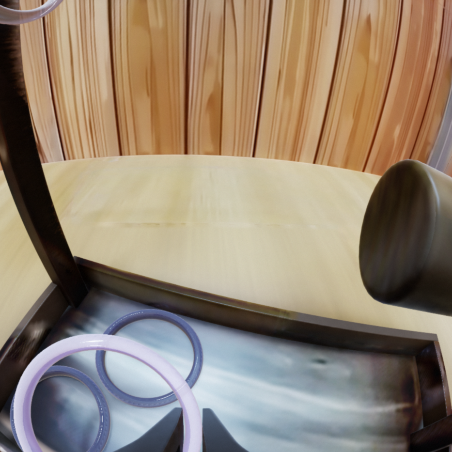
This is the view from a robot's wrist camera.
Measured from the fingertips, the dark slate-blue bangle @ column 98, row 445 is 2.7 in away.
